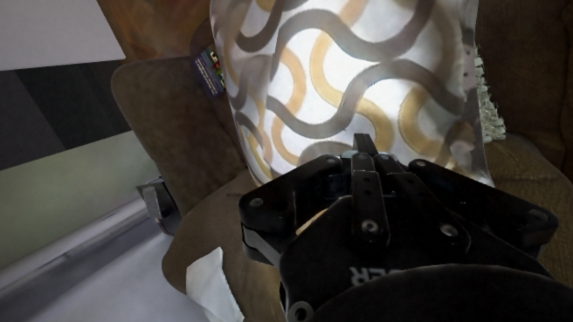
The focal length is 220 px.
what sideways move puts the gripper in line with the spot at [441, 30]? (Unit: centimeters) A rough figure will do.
right 9 centimeters

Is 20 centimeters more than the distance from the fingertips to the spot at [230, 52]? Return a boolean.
false

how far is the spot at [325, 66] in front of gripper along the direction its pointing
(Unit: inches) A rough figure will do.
5 inches

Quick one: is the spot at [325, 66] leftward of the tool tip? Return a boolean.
true

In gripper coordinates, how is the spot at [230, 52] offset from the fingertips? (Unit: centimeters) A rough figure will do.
left 19 centimeters, up 6 centimeters and forward 23 centimeters

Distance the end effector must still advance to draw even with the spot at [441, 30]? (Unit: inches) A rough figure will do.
4 inches

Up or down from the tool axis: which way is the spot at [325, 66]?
up

